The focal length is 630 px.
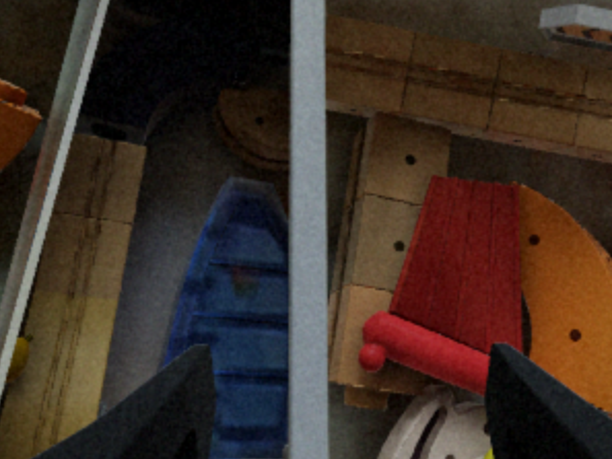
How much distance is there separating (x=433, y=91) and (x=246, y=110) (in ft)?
0.344

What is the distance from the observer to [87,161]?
0.913 feet

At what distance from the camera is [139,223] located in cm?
32.0

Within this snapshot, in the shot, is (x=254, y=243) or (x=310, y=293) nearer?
(x=310, y=293)

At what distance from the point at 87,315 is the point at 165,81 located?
11.4cm

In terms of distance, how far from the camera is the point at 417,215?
24.3 cm

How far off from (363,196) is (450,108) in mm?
50

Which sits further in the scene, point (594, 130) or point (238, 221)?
point (238, 221)

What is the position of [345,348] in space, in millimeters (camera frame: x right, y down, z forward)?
(15, 43, 227)

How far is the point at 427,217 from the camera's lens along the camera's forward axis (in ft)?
0.779

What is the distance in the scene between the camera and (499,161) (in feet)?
0.963

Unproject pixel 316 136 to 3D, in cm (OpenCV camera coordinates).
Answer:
(0.3, -2.5, 16.5)

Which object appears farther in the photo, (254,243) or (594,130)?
(254,243)

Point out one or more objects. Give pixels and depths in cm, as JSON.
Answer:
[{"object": "long tan track", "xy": [386, 71], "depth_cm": 24.6}]

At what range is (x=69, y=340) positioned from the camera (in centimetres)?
26.6

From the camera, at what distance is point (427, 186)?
246 millimetres

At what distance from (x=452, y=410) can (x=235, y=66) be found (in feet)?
0.632

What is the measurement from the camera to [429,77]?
9.66 inches
